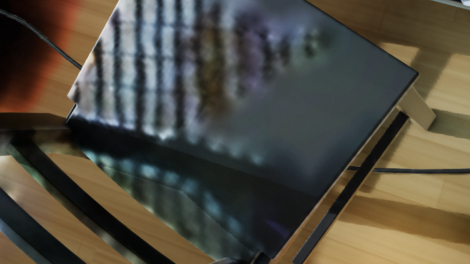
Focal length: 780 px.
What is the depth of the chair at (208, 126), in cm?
105.7
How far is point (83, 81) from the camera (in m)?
1.197
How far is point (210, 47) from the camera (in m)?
1.150
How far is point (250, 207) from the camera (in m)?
1.088
